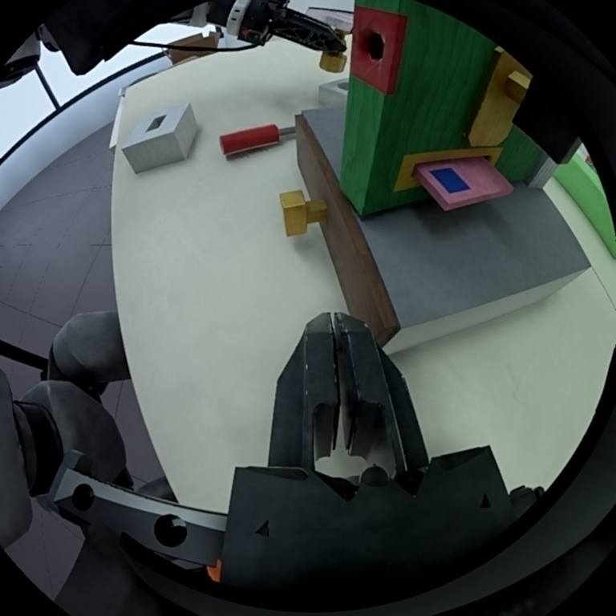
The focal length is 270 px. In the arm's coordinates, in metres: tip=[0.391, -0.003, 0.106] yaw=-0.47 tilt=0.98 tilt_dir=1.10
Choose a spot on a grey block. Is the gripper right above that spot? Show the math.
Grey block: pixel (161, 135)
Where the gripper would land: (327, 339)
Gap right in the image ≈ -0.134 m
Gap up in the image ≈ 0.164 m
Image right, in the arm's axes = (cos(yaw), sin(yaw)) = (cos(-0.47), sin(-0.47)) = (0.892, -0.453)
Image up, in the arm's axes = (-sin(yaw), cos(yaw)) = (0.453, 0.892)
Move = gap right × image right + gap up × image up = -0.134 × (0.892, -0.453) + 0.164 × (0.453, 0.892) = (-0.045, 0.207) m
Target = tip + move = (0.391, -0.003) + (-0.045, 0.207) = (0.346, 0.204) m
Length of the move = √((-0.045)² + 0.207²) = 0.212 m
Lined up (within 0.02 m)? 0.212 ≥ 0.02, so no
